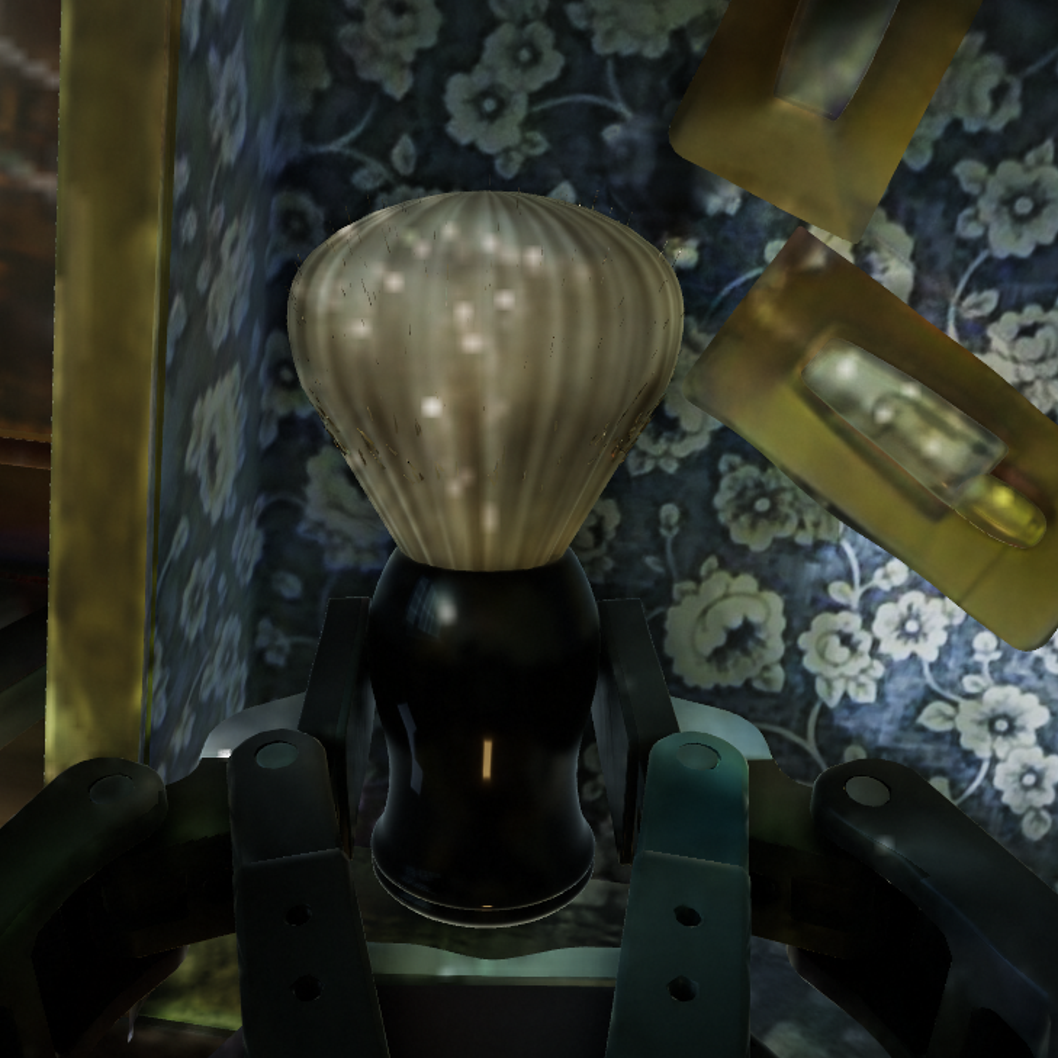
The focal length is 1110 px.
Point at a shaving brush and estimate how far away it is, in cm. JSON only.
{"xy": [501, 388], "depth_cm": 13.4}
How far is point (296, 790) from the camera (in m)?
0.128
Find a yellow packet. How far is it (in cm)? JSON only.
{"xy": [794, 70], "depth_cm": 17.0}
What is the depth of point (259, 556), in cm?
19.3
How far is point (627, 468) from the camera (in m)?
0.187
